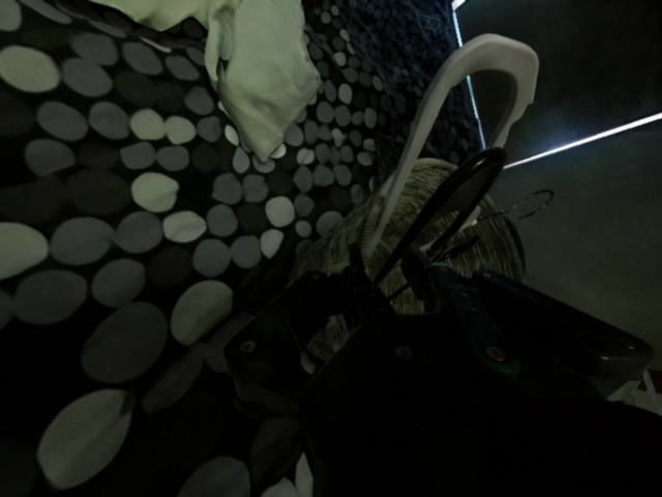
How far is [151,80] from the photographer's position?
12.61 inches

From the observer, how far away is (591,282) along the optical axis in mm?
927

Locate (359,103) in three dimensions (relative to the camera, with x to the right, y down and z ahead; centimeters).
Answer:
(6.8, -34.5, 58.4)

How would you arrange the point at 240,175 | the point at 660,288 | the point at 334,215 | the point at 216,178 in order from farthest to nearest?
the point at 660,288
the point at 334,215
the point at 240,175
the point at 216,178

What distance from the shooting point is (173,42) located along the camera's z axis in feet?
1.253

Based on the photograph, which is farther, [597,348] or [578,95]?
[578,95]

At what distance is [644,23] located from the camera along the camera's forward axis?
0.725m

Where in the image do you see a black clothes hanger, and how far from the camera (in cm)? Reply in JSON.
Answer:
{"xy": [473, 186], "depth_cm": 12.0}

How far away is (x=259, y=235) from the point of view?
40.1cm

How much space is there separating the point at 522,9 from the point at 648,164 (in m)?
0.703

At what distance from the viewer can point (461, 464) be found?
0.105 feet

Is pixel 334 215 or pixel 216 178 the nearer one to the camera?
pixel 216 178

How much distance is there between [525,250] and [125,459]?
1.348m

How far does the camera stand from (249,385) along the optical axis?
76 millimetres

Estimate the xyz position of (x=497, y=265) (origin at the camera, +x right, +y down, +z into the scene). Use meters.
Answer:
(0.231, 0.024, 0.343)

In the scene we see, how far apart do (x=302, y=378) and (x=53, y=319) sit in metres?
0.328

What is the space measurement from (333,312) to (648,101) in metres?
1.238

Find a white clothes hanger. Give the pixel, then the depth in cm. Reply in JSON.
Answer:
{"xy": [523, 56], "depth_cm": 10.7}

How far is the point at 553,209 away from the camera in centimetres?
97.2
